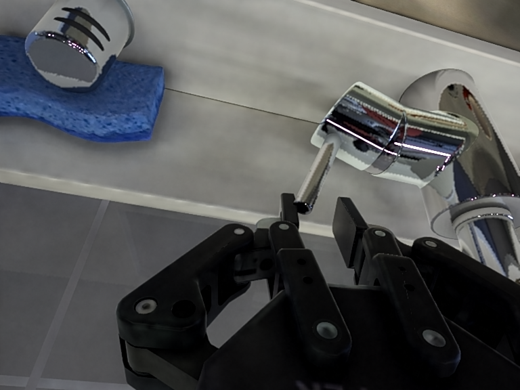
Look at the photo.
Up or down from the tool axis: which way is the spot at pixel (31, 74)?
Up.
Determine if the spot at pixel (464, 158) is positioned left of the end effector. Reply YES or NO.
NO.
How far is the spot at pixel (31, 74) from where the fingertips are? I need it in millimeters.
Around 194 mm.
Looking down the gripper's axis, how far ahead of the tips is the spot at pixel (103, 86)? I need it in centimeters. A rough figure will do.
Around 5 cm.
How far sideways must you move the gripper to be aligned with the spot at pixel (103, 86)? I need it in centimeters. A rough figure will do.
13 cm left.
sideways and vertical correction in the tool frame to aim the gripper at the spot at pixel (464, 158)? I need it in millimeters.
88 mm right, 26 mm up.
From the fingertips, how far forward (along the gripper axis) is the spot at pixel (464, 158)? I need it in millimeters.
Around 17 mm.
